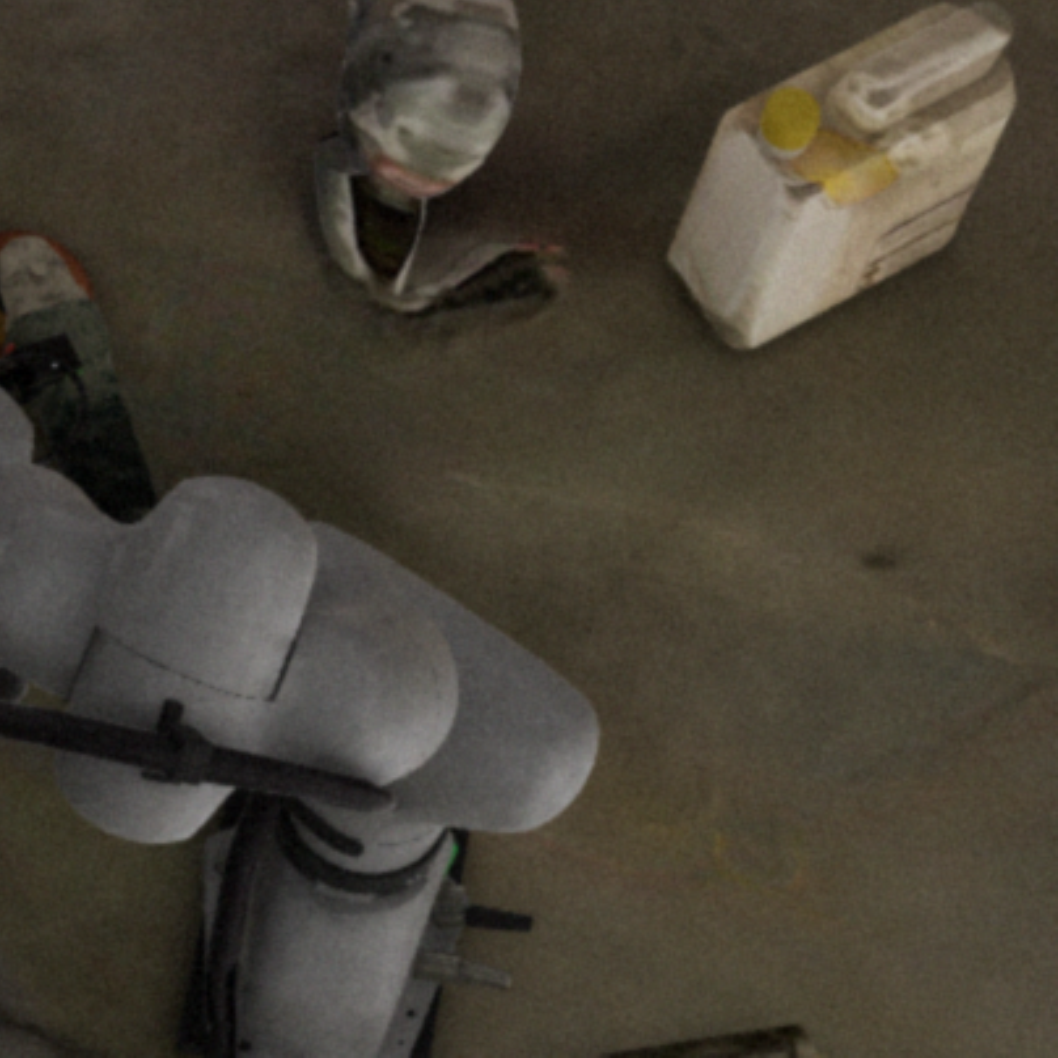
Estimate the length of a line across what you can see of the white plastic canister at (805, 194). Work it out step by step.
Physical size ~ 29.8 cm
Endpoints: (670, 266), (1013, 84)
Size in the image = sqrt((1013 - 670)**2 + (266 - 84)**2) = 388 px
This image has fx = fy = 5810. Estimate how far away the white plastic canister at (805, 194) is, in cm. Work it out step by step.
Distance from the camera = focal length * physical size / size in the image = 5810 * 29.8 / 388 = 446.2 cm
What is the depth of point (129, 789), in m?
3.414
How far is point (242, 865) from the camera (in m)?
3.889
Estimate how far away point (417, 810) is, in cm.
374.9
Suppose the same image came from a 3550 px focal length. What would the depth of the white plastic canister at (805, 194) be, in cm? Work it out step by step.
Distance from the camera = focal length * physical size / size in the image = 3550 * 29.8 / 388 = 272.7 cm
